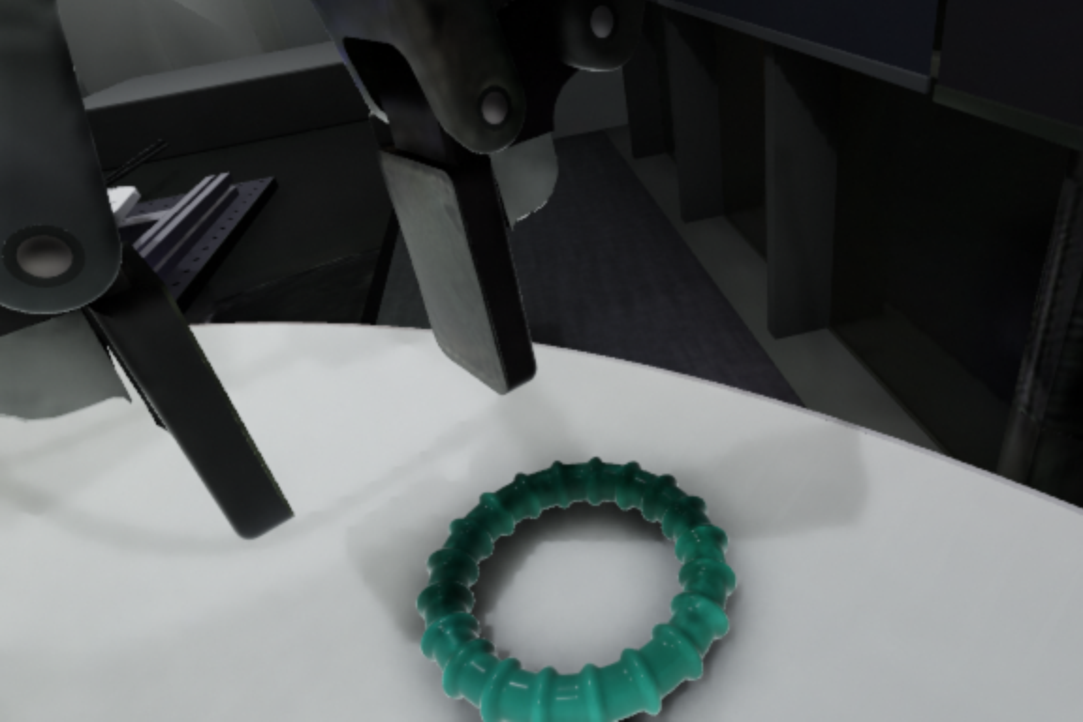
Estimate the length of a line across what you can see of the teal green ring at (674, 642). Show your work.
Real size ≈ 6.1 cm
Edge pixels: (423, 589), (735, 589)
Apparent size = 735 - 423 = 312 px
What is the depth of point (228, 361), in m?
0.244
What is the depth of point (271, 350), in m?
0.247
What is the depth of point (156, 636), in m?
0.145
